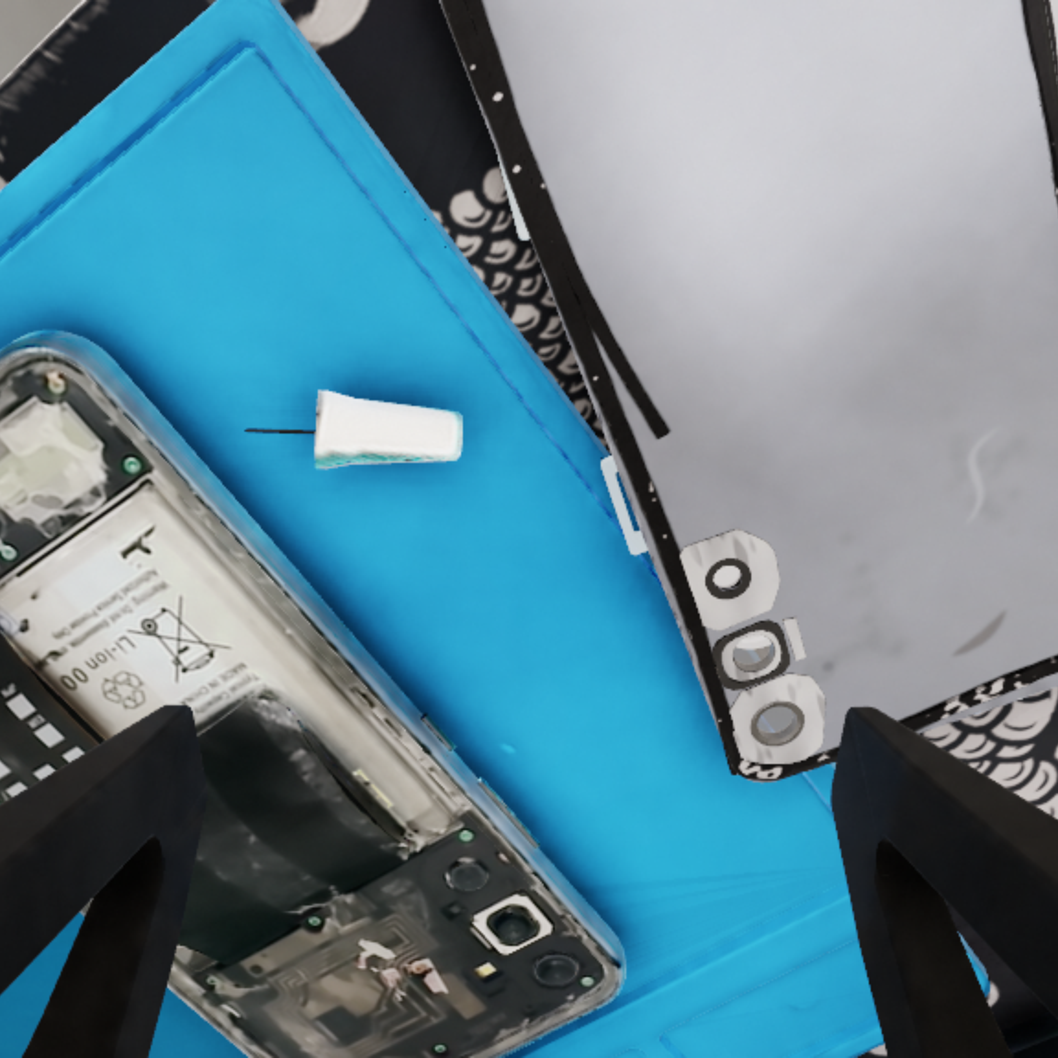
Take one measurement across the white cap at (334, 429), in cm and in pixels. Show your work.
Real span ≈ 3.3 cm
Edge pixels: (244, 429), (462, 429)
Span in pixels = 462 - 244 = 218 px
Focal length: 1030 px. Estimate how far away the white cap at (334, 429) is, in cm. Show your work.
Distance = focal length × real span / span in pixels = 1030 × 3.3 / 218 = 15.6 cm
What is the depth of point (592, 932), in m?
0.199
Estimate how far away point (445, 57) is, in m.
0.143
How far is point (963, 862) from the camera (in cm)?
8.6
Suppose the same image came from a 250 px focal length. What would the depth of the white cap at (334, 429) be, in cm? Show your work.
Distance = focal length × real span / span in pixels = 250 × 3.3 / 218 = 3.8 cm
